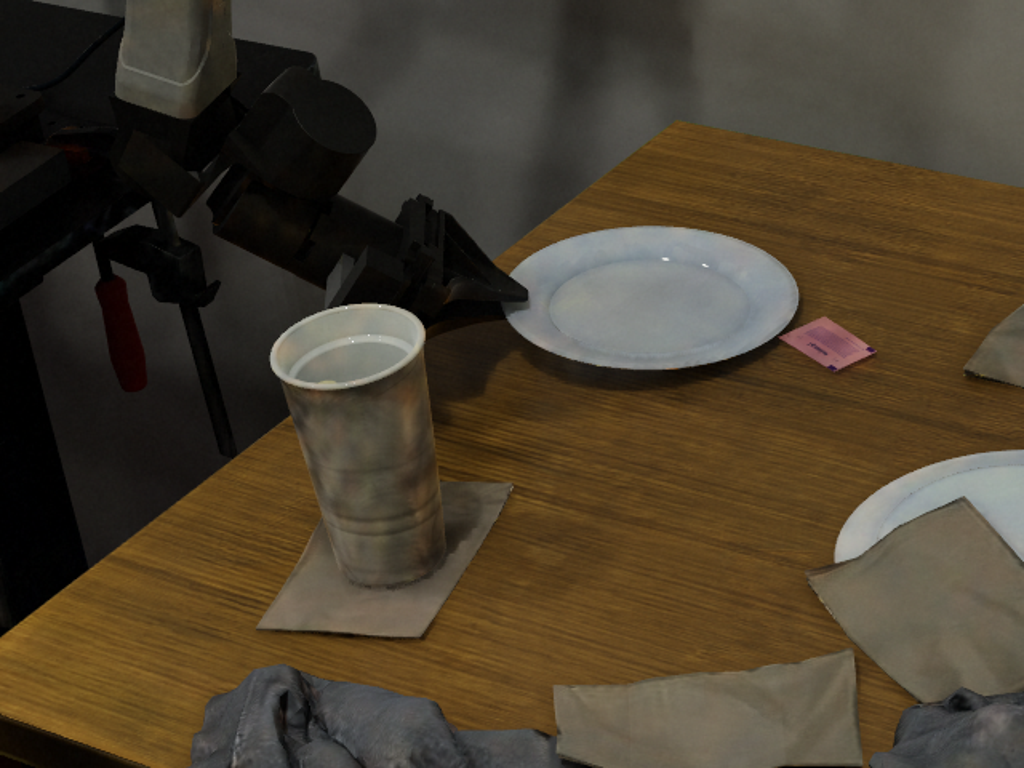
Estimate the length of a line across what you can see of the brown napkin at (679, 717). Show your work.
Actual size ~ 16.2 cm
Opposite edges: (556, 726), (857, 706)
Size in the image = sqrt((857 - 556)**2 + (726 - 706)**2) = 302 px
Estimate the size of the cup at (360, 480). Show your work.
Actual size ~ 16.4 cm
Opposite edges: (343, 305), (371, 586)
Size in the image = sqrt((371 - 343)**2 + (586 - 305)**2) = 282 px
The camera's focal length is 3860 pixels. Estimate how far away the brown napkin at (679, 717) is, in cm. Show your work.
Distance = focal length * actual size / size in the image = 3860 * 16.2 / 302 = 207.1 cm
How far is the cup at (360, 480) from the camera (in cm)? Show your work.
Distance = focal length * actual size / size in the image = 3860 * 16.4 / 282 = 224.5 cm
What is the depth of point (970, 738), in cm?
192.6
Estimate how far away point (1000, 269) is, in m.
2.454
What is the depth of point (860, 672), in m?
2.098
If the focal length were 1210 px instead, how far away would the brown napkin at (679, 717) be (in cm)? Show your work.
Distance = focal length * actual size / size in the image = 1210 * 16.2 / 302 = 64.9 cm
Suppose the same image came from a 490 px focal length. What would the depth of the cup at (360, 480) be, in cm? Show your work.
Distance = focal length * actual size / size in the image = 490 * 16.4 / 282 = 28.5 cm
